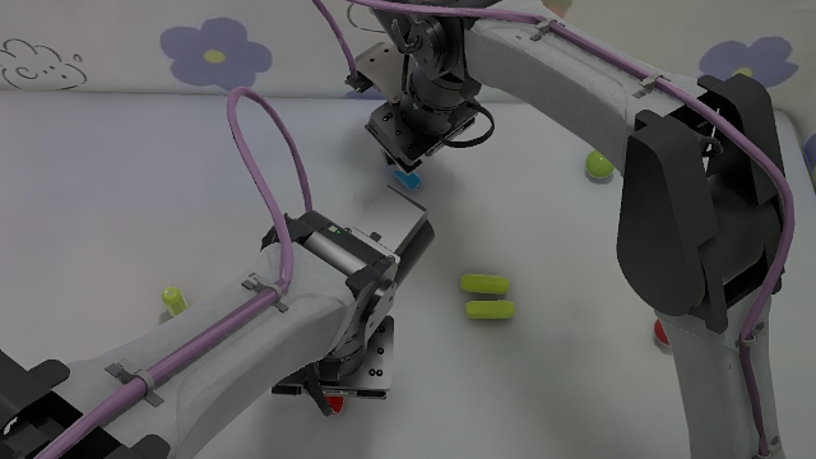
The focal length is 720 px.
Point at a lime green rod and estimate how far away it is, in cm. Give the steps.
Position in the image: (476, 281)
Edge pixels: (460, 281), (508, 285)
Span in the image = √((508 - 460)² + (285 - 281)²) = 48 px
True span ≈ 5.3 cm
Distance = focal length × true span / span in the image = 720 × 5.3 / 48 = 79.5 cm
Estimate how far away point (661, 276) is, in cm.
44.7
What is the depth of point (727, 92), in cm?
42.4
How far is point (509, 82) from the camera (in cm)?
53.0
